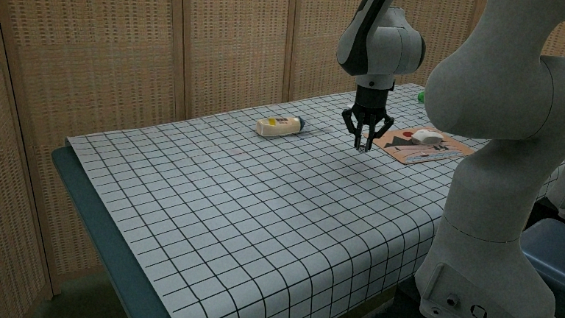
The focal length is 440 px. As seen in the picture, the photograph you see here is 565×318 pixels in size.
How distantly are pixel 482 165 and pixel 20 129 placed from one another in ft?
4.291

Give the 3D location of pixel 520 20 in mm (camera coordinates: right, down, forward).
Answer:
(276, -161, 506)

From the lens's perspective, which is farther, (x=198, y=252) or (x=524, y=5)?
(x=198, y=252)

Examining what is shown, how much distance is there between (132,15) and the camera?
53.54 inches

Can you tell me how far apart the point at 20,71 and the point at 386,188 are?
1.085 m

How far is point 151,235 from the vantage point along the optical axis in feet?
2.617

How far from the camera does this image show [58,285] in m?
1.609

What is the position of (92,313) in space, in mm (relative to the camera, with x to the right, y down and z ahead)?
(-676, 551, 1552)

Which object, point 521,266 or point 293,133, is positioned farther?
point 293,133

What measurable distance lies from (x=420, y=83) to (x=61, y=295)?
6.112 feet

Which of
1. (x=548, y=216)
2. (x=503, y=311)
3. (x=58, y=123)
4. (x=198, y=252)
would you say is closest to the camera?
(x=503, y=311)

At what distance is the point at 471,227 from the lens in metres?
0.613

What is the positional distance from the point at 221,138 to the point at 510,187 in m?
0.801

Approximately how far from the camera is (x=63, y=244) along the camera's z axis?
155.7cm

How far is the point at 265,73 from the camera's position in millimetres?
1772

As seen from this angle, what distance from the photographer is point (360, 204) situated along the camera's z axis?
3.106 ft

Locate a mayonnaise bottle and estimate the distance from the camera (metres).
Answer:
[291,125], 1.248 metres

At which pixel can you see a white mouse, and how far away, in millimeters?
(422,135), 1253 millimeters

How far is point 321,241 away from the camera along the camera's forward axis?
819 mm
